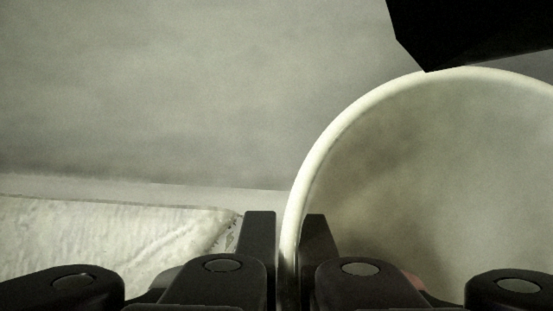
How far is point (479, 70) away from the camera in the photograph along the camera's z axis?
111 millimetres

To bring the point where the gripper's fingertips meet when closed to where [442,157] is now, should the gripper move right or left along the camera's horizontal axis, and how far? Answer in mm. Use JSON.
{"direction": "right", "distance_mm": 42}

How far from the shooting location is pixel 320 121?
0.575 ft

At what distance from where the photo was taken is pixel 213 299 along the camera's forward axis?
0.199 ft

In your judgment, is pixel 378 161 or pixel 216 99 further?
pixel 216 99

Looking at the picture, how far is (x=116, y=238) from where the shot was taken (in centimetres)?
15.9

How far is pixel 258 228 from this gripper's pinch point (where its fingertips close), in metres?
0.02

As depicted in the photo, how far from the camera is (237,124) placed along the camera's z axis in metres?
0.18

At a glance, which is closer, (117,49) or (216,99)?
(117,49)

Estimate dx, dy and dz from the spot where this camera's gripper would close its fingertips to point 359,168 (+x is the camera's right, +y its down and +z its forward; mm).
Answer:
(19, -20, 21)

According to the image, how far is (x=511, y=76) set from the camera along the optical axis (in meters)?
0.11

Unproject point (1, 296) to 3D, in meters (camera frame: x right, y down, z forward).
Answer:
(-0.032, 0.016, 0.062)

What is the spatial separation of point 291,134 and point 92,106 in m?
0.07

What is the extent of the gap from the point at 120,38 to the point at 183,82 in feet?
0.08

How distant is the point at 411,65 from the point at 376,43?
1.4cm

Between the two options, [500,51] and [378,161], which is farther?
[378,161]

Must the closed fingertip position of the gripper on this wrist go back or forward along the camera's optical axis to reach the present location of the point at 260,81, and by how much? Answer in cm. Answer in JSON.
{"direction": "forward", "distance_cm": 3.5}

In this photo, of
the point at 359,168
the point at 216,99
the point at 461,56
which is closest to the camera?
the point at 461,56

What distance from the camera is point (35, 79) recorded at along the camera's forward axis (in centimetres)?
15.3

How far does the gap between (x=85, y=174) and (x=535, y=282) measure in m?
0.20

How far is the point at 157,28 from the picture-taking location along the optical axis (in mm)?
131

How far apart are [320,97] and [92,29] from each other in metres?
0.07

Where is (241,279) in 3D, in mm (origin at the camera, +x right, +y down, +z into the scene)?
(-4, 16, 67)

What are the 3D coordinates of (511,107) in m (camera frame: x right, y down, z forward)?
(0.052, -0.011, 0.118)

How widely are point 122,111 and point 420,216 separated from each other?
102 millimetres

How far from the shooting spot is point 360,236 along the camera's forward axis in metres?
0.20

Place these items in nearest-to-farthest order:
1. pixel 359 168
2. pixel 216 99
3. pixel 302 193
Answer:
pixel 302 193 < pixel 359 168 < pixel 216 99
